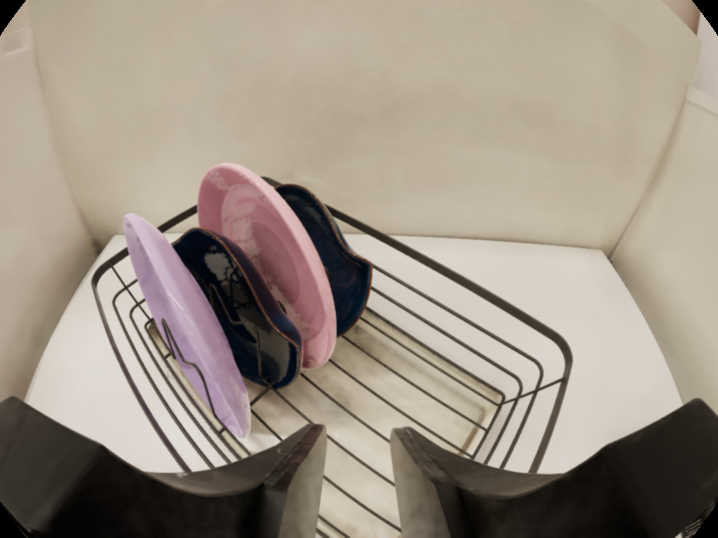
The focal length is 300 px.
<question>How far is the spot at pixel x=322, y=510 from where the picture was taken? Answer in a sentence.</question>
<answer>That's 8.4 inches.</answer>
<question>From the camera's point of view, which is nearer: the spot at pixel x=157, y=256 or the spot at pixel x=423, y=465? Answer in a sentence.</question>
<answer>The nearer one is the spot at pixel x=423, y=465.</answer>
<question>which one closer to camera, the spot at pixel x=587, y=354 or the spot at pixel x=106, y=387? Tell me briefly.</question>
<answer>The spot at pixel x=106, y=387, by the look of it.</answer>
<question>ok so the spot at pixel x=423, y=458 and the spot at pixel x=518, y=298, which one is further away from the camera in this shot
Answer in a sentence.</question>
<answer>My answer is the spot at pixel x=518, y=298.</answer>
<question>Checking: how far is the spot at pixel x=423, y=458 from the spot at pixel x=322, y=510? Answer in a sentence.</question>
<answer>That's roughly 9.2 inches.</answer>
